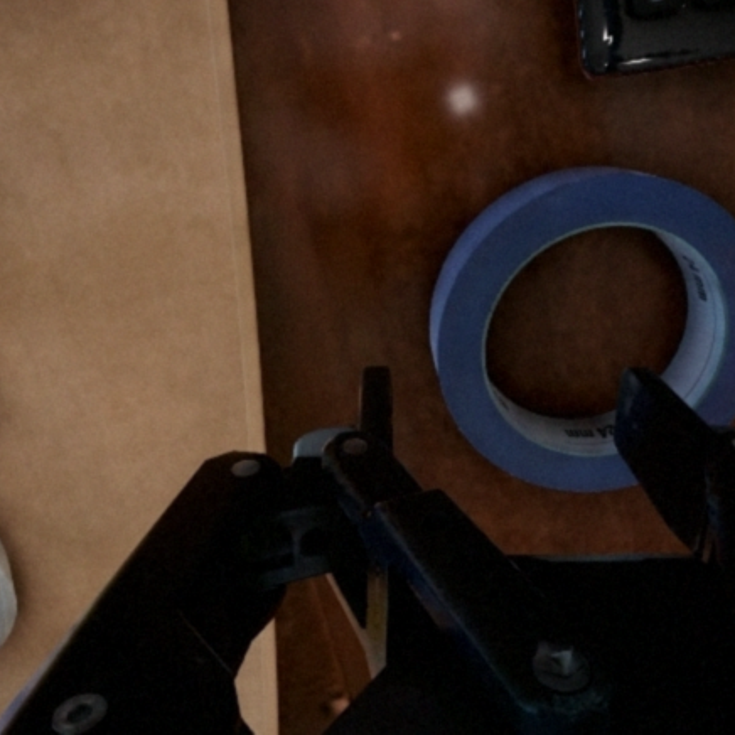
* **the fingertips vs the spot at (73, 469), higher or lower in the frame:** Higher
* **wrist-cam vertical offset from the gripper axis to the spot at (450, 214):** Up by 0.03 metres
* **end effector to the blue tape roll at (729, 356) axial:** 0.05 metres
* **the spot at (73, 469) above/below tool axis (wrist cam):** Down by 0.06 metres
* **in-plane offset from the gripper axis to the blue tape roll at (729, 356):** Right by 0.08 metres / down by 0.01 metres
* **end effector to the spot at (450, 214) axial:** 0.08 metres
